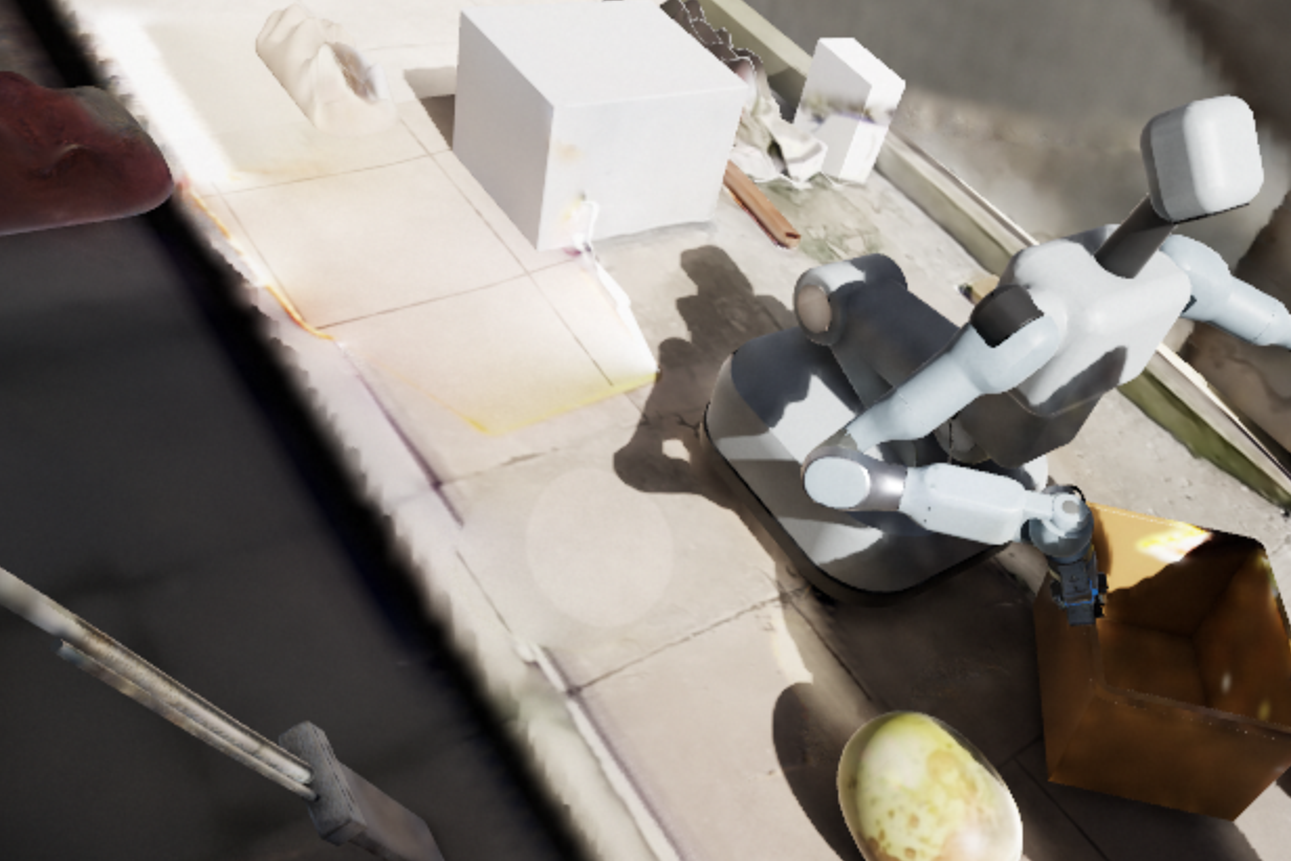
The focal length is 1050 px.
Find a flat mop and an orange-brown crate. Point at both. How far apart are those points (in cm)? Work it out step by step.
Flat mop: at (321, 790), depth: about 114.7 cm
Orange-brown crate: at (1153, 721), depth: about 171.0 cm
Offset across the image: about 111.0 cm
Depth offset = 171.0 - 114.7 = 56.3 cm
Straight-line distance = sqrt(offset across the image^2 + depth offset^2) = sqrt(111.0^2 + 56.3^2) = 124.5 cm
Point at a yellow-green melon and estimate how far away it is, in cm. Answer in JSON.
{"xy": [902, 790], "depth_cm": 155.9}
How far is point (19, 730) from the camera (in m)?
1.49
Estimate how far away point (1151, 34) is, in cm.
259.3
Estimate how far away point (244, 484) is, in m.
1.88
